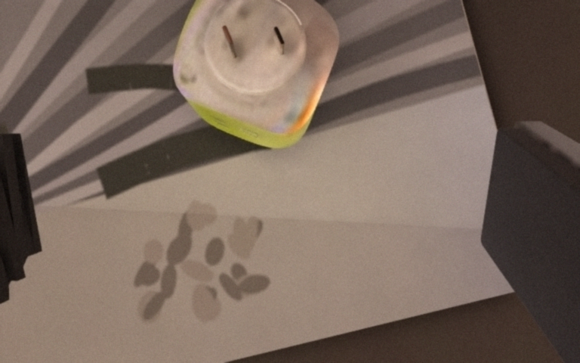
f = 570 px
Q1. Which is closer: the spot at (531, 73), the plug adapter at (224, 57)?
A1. The plug adapter at (224, 57).

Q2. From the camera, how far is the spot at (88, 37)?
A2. It's roughly 27.7 centimetres from the lens.

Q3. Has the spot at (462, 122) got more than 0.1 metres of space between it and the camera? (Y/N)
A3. Y

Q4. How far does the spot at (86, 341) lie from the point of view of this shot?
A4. 25.8 centimetres, roughly.

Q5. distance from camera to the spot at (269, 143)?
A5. It's 24.8 centimetres away.

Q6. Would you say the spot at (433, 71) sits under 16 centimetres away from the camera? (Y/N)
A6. N

